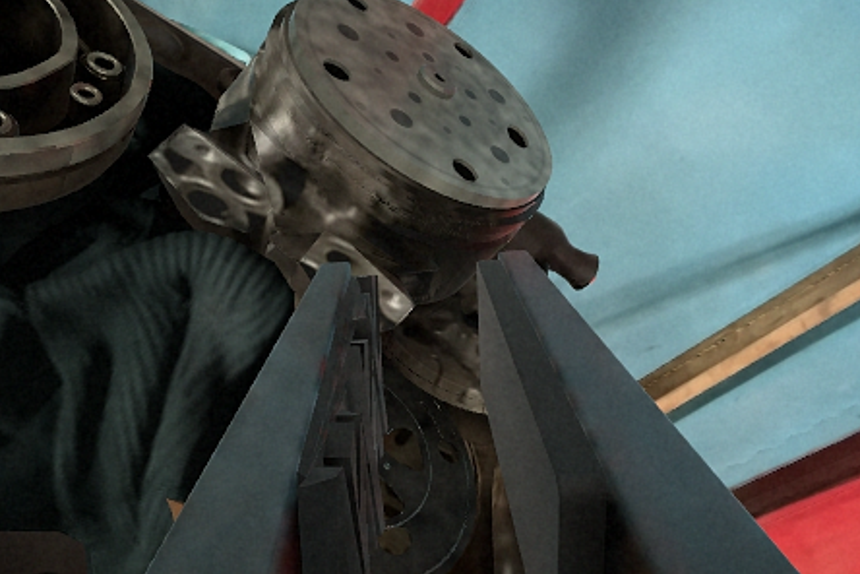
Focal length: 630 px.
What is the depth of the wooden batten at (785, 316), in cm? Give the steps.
Actual size ≈ 6.6 cm
Endpoints: (773, 296), (797, 336)
Size in the image = √((797 - 773)² + (336 - 296)²) = 47 px
Distance from the camera = focal length · actual size / size in the image = 630 · 6.6 / 47 = 88.5 cm
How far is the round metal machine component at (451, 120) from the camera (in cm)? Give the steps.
Actual size ≈ 10.9 cm
Endpoints: (296, 4), (542, 189)
Size in the image = √((542 - 296)² + (189 - 4)²) = 308 px
Distance from the camera = focal length · actual size / size in the image = 630 · 10.9 / 308 = 22.3 cm
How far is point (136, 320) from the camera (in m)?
0.182
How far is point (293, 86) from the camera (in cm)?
20.4
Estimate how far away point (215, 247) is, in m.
0.199
